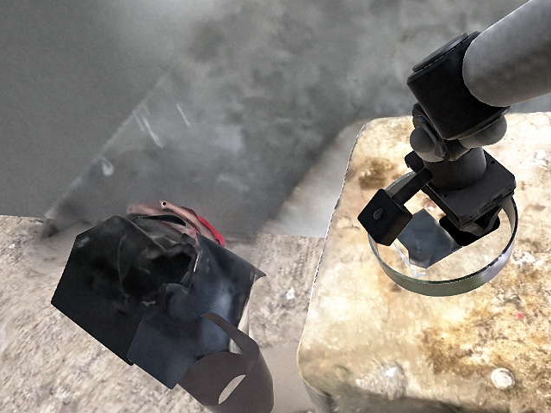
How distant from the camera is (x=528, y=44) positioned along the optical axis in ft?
1.08

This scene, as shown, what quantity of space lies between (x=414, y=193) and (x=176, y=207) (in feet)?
2.00

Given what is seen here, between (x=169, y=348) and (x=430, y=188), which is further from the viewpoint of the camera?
(x=169, y=348)

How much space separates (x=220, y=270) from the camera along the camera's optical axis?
1.00 meters

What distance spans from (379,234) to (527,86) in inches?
9.57

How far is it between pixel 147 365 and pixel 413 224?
17.72 inches

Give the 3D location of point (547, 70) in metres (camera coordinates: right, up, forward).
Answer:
(0.155, 0.078, 0.328)

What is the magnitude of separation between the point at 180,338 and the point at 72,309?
21.5cm

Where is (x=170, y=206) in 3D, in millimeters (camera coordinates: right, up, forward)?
(-191, -1, 1062)

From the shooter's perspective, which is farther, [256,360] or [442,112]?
[256,360]

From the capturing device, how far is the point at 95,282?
3.372 feet

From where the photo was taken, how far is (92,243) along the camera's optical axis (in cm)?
107.6

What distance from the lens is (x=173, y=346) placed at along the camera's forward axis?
2.882ft

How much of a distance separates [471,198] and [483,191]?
0.042 feet

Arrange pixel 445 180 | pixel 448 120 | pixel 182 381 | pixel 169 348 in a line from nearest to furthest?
pixel 448 120
pixel 445 180
pixel 169 348
pixel 182 381

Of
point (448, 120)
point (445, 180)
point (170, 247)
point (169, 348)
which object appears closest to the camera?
point (448, 120)

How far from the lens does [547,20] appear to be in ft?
1.03

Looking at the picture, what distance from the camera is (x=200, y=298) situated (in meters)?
0.96

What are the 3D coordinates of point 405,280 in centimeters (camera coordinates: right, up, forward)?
(14.2, -8.2, 63.6)

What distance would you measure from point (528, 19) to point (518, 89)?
45 mm

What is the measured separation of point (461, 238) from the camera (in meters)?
0.63

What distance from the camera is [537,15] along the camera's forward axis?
321 millimetres

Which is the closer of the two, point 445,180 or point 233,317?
point 445,180
